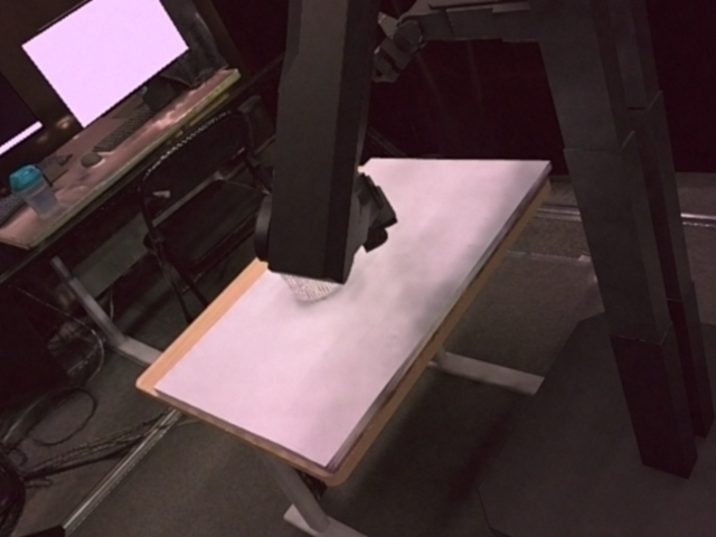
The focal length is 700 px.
greater camera distance (the folding chair seen at 209,244, the white rectangular slab seen at 276,360): The folding chair.
the shaker bottle seen at 22,185 farther than the spot at 666,241 by: 99 cm.
depth gap the spot at 100,436 vs the spot at 658,468: 112 cm.
